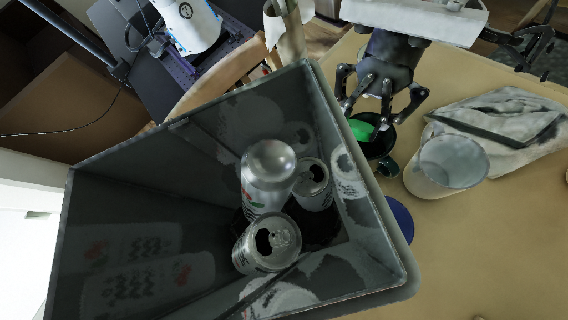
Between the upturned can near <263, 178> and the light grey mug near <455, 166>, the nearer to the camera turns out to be the upturned can.
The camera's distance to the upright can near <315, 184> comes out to 10 in.
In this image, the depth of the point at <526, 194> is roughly 14 in.
